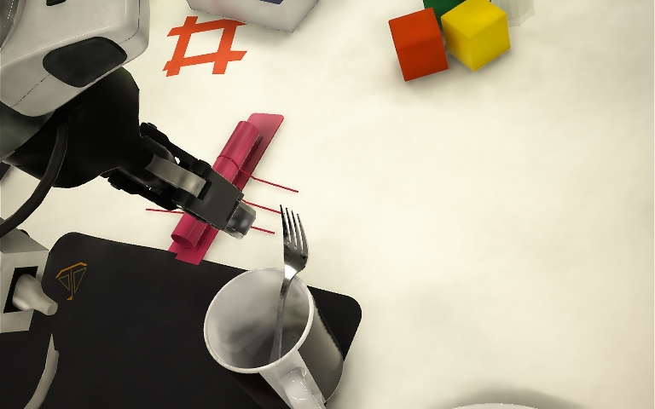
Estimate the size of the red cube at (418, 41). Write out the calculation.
Actual span ≈ 6.8 cm
Endpoints: (410, 13), (427, 74)
Span in the image = √((427 − 410)² + (74 − 13)²) = 63 px
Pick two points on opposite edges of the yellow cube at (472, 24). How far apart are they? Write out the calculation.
Actual span ≈ 6.9 cm
Endpoints: (458, 4), (495, 58)
Span in the image = √((495 − 458)² + (58 − 4)²) = 65 px
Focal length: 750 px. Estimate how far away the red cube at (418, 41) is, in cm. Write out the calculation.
Depth = focal length × actual span / span in the image = 750 × 6.8 / 63 = 81.0 cm
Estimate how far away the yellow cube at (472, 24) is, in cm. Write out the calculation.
Depth = focal length × actual span / span in the image = 750 × 6.9 / 65 = 79.6 cm
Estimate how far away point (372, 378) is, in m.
0.621
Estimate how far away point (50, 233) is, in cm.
83.3
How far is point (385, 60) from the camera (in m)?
0.844
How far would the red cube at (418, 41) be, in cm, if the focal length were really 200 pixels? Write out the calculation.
Depth = focal length × actual span / span in the image = 200 × 6.8 / 63 = 21.6 cm
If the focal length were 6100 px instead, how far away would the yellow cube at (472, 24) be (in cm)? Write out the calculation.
Depth = focal length × actual span / span in the image = 6100 × 6.9 / 65 = 647.5 cm
